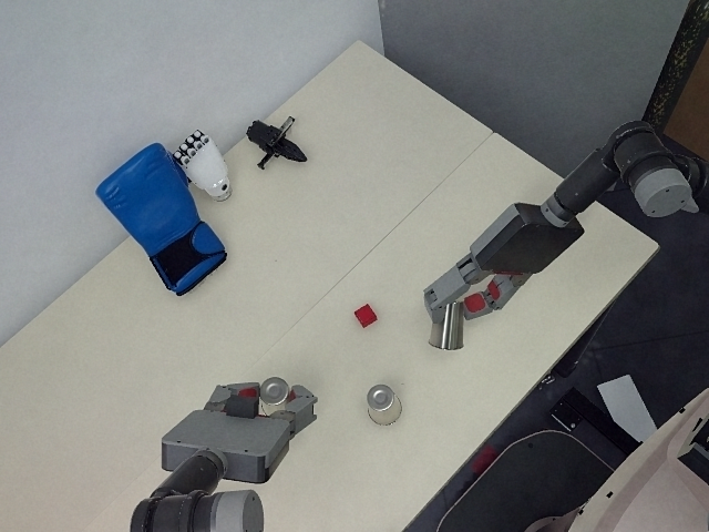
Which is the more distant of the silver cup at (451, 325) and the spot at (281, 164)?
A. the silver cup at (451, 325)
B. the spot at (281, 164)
B
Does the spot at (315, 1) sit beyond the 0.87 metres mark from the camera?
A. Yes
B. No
A
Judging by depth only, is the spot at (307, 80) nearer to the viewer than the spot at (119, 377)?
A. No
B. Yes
A
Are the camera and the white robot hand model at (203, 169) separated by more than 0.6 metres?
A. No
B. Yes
B
